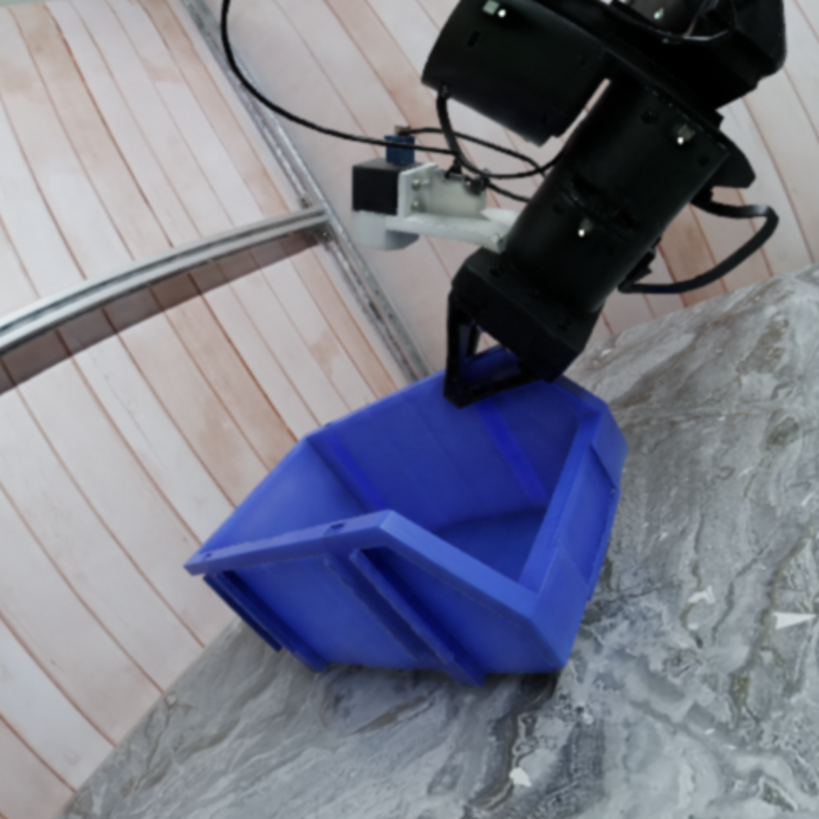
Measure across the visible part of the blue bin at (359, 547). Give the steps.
Physical size: about 17.6 cm
Opposite edges: (389, 669), (417, 381)
Size in the image = sqrt((417 - 389)^2 + (669 - 381)^2) = 289 px
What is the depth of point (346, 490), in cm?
42.9
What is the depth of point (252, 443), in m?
0.642
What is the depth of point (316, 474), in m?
0.413
